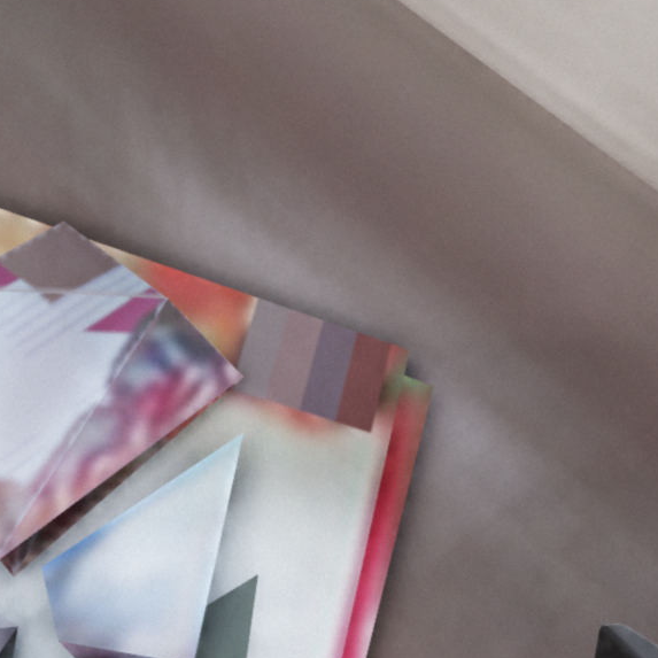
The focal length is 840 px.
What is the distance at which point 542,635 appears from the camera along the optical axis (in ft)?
0.693

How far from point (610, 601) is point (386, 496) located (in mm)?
64

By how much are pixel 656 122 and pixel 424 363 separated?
0.106 meters

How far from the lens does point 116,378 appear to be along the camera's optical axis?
211 mm

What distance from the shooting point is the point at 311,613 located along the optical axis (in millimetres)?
201

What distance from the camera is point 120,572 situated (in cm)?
18.4

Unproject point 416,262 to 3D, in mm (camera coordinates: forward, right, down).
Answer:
(246, 26, -20)

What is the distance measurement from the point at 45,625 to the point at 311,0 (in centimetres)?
20.4

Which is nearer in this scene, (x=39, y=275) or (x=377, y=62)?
(x=39, y=275)

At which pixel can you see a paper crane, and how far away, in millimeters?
(170,541), 189 millimeters

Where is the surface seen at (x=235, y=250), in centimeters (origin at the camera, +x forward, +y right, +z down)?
(24.4, -2.7, -2.3)

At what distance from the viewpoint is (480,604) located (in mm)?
213

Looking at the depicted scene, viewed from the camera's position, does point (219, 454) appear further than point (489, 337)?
No

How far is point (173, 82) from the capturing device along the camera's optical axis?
263 millimetres

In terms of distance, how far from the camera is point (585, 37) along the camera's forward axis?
0.826 ft

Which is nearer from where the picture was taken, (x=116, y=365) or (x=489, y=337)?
(x=116, y=365)

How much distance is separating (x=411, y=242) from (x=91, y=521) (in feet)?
0.388

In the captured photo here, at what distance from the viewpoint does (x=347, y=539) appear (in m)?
0.208
